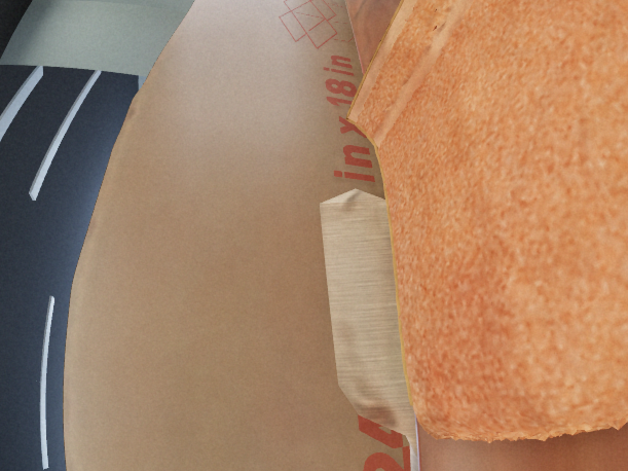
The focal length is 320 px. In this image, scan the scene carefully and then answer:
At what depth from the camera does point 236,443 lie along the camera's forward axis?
11.9 centimetres

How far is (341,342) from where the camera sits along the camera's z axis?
151 mm

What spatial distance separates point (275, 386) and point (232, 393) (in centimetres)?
2.0

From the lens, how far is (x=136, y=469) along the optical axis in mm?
102

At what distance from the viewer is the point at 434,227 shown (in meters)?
0.101

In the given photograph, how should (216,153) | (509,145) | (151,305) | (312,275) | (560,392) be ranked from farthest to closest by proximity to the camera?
1. (216,153)
2. (312,275)
3. (151,305)
4. (509,145)
5. (560,392)

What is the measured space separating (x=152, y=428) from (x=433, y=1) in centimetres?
21.8

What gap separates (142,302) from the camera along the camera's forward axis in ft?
0.458

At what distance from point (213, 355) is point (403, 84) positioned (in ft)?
0.496

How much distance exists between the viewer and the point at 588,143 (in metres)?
0.048

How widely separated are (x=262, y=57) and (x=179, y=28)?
0.328 feet

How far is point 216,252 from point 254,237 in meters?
0.022

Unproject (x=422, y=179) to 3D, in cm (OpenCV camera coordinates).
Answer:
(4.0, -2.1, 11.2)

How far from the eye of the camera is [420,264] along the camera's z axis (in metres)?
0.105

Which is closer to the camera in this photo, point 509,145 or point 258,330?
point 509,145

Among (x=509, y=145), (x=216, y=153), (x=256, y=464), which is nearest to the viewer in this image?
(x=509, y=145)

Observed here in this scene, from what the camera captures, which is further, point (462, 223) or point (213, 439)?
point (213, 439)

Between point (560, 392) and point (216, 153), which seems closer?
point (560, 392)

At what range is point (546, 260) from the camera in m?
0.057

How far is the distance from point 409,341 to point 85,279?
156 millimetres

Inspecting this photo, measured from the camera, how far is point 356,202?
18.3 cm

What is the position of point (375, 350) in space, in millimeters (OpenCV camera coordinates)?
(29, 55, 145)

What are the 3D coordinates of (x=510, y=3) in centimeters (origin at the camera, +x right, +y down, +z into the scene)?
(5.8, -7.2, 6.7)
